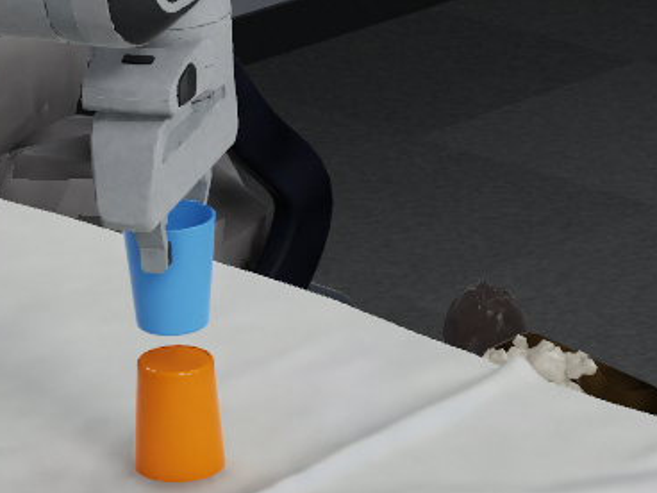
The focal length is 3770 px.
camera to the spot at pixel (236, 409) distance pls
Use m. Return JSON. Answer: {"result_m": 2.69}
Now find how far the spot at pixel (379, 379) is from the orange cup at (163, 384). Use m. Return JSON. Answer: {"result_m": 0.24}
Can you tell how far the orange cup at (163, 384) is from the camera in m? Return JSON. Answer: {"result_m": 2.55}
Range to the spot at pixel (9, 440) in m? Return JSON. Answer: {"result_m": 2.65}
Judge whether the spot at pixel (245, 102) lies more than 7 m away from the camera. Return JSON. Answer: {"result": false}
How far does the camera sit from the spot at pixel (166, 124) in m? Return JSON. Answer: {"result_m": 2.42}
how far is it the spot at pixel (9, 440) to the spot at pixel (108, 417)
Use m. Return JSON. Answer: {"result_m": 0.08}
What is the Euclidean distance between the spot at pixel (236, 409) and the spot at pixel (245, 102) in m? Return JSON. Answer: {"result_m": 0.67}
